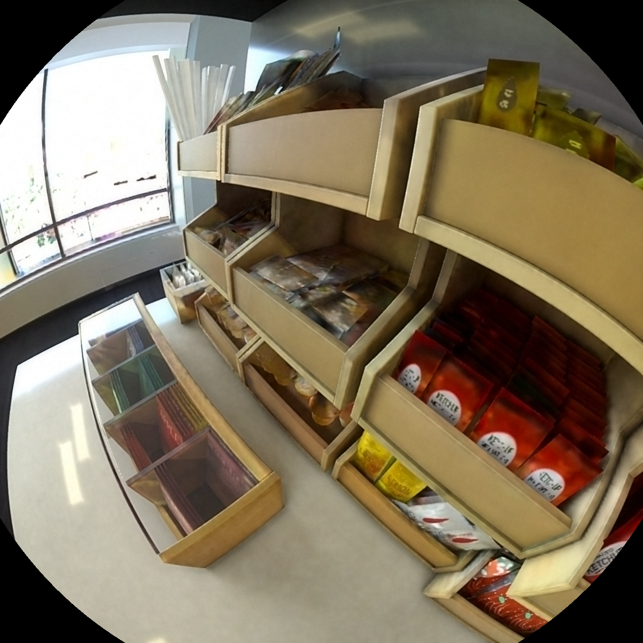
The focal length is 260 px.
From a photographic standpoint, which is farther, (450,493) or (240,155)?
(240,155)

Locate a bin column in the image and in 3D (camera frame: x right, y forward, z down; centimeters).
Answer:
(454,174), at (4.6, 7.2, -5.1)

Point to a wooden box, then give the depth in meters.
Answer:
(165,441), 0.171 meters

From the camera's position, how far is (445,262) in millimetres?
142

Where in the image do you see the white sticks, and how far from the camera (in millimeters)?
(183, 78), 188 millimeters

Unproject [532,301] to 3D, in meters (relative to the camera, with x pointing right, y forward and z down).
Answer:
(0.186, 0.175, -0.018)

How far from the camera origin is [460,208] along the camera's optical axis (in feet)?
0.247

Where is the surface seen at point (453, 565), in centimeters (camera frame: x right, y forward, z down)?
(11.4, 13.1, 21.0)

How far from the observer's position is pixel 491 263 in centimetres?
7.1

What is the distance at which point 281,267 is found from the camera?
0.236 meters

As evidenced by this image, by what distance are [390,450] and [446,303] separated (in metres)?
0.104

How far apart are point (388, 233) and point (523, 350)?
18.8 centimetres

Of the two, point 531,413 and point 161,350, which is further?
point 161,350

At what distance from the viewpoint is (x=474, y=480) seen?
0.340 feet

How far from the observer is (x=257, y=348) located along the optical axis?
316mm

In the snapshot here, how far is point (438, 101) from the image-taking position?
66mm

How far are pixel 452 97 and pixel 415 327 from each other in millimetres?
124

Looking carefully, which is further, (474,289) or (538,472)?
(474,289)

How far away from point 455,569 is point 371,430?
0.167 meters

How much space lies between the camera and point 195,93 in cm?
21.2
